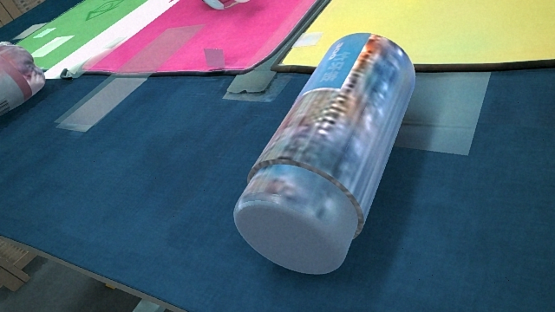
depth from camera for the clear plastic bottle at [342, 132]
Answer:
Close to 17.0 cm.
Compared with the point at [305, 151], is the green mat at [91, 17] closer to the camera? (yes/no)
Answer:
no
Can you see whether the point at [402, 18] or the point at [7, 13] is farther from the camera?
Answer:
The point at [7, 13] is the more distant one.
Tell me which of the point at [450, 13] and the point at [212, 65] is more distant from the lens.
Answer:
The point at [212, 65] is deeper.
